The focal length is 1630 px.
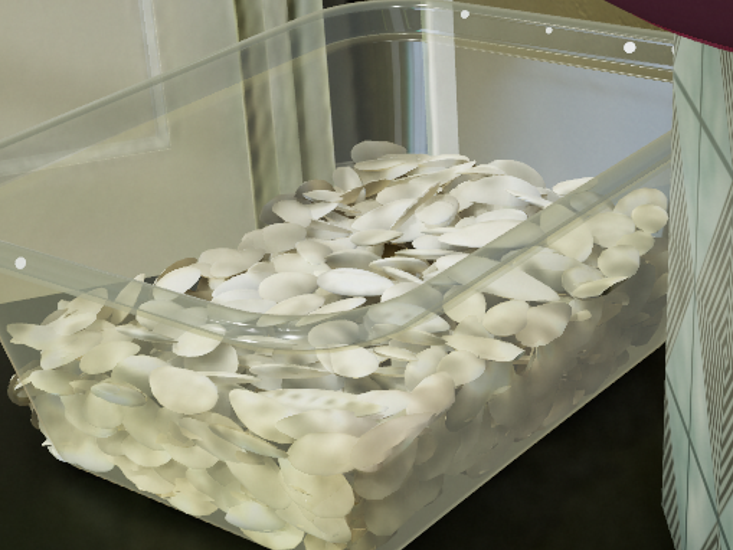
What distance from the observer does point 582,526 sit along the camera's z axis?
13.48 inches

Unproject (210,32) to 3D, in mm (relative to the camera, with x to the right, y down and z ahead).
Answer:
(-193, -300, 2024)

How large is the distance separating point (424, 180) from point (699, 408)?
15.1cm

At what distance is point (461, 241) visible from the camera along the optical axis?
391 mm

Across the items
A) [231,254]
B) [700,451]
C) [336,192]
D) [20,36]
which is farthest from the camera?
[20,36]

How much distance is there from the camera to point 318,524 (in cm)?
31.8

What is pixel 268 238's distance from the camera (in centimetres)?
41.5

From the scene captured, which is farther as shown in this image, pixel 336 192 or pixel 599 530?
pixel 336 192

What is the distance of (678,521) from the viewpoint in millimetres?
326

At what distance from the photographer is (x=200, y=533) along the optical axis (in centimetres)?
34.9

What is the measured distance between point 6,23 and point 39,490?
166.8 cm

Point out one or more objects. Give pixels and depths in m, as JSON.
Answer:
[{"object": "pumpkin seed", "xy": [375, 284], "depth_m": 0.373}]

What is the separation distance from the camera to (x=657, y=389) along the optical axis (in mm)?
394

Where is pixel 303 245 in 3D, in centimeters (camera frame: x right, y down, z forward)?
(-1.6, -0.7, 40.5)

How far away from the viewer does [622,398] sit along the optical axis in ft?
1.284

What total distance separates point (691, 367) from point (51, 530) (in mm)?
143

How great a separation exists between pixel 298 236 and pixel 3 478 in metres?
0.095
